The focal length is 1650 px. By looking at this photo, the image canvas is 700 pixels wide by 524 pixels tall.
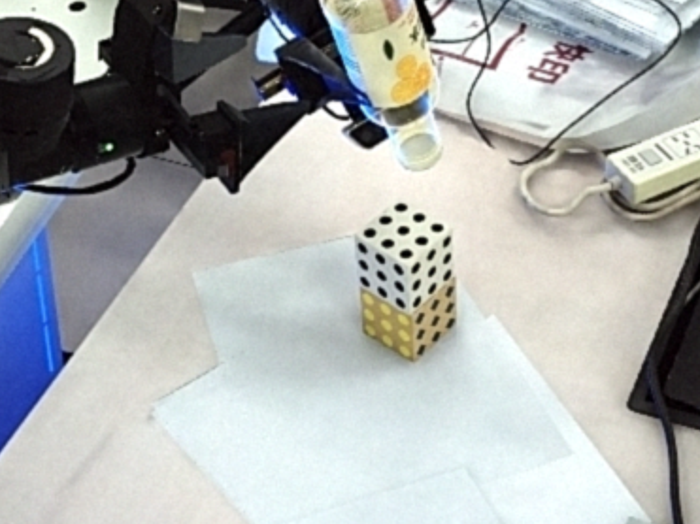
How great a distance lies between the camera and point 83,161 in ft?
3.540

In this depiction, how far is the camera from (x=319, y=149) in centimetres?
157.6

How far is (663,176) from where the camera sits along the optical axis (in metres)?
1.460

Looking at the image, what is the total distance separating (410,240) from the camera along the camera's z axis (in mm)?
1315

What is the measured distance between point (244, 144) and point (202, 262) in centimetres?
37.8

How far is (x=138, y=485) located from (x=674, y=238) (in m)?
0.519

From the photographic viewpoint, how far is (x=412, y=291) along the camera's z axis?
1318 mm

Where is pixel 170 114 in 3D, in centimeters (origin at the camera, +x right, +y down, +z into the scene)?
(-12.0, -10.0, 111.0)

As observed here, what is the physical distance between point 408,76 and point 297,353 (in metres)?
0.300

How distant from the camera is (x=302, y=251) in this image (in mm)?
1477

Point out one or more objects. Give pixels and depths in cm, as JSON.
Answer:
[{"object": "white paper sheet", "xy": [348, 443], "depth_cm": 131.9}]

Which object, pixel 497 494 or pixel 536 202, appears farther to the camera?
pixel 536 202

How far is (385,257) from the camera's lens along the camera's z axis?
1308 millimetres

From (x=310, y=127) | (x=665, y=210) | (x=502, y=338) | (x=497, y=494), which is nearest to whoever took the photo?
(x=497, y=494)

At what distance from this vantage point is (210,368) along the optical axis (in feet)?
4.548

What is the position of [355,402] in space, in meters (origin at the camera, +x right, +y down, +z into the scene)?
(0.005, 0.114, 1.349)

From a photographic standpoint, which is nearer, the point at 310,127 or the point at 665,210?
the point at 665,210

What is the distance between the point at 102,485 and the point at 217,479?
90 millimetres
